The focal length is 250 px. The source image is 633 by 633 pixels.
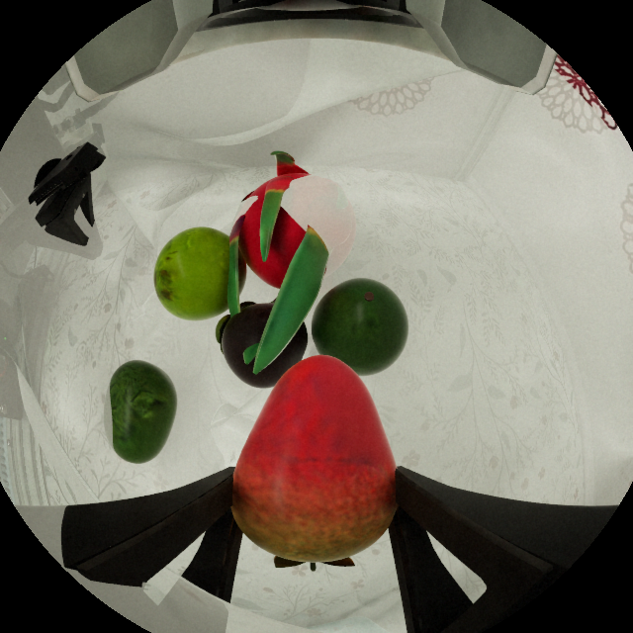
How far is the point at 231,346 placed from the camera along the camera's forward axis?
148 millimetres

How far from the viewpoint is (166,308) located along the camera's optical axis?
0.166 m

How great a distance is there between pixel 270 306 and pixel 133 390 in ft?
0.356

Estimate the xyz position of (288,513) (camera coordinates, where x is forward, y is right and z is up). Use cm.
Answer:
(4.6, -0.7, -4.8)

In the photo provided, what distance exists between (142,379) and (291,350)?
10.1 centimetres

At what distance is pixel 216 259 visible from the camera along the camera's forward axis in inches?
6.14

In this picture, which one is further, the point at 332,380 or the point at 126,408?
the point at 126,408

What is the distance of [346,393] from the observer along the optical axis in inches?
2.59

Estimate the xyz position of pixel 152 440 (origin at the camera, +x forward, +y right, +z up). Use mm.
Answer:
(121, -106, -81)

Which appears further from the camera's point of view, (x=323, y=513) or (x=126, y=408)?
(x=126, y=408)

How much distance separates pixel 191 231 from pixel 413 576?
210 millimetres

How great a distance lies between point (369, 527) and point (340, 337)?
0.366ft

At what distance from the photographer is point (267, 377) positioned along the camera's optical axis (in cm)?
14.8

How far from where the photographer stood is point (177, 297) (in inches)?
6.04

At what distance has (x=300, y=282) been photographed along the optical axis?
0.438ft

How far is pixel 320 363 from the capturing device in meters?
0.073
